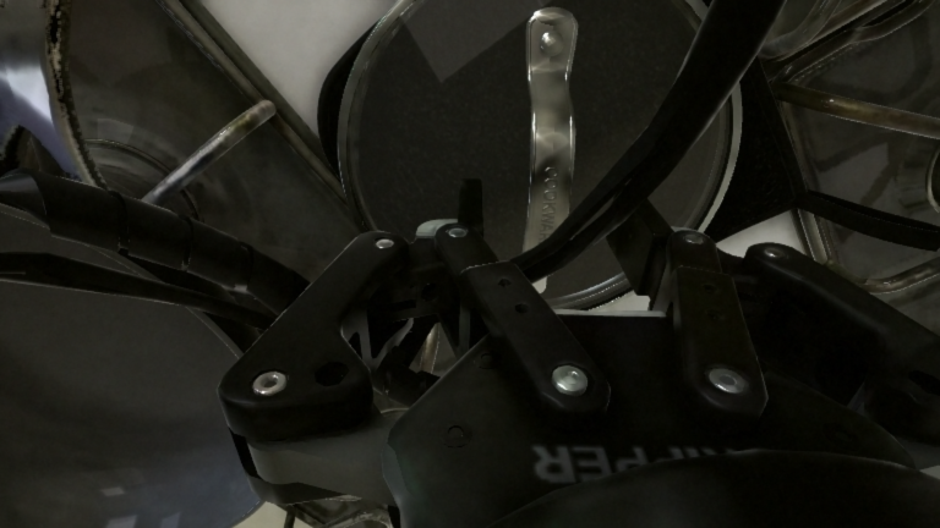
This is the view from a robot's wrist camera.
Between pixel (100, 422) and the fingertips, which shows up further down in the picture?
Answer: Pixel (100, 422) is further down in the picture.
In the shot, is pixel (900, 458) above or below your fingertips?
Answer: In the shot, pixel (900, 458) is below the fingertips.
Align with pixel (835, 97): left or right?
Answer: That's right.
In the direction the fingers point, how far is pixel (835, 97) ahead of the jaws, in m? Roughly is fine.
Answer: Estimated 0.03 m.
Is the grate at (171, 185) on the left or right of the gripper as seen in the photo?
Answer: Left for the grate at (171, 185).
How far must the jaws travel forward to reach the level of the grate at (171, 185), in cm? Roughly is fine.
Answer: Something like 2 cm.
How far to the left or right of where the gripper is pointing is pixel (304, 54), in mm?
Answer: It comes to 94 mm to the left.
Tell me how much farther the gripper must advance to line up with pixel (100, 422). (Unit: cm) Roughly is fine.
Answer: Close to 2 cm.
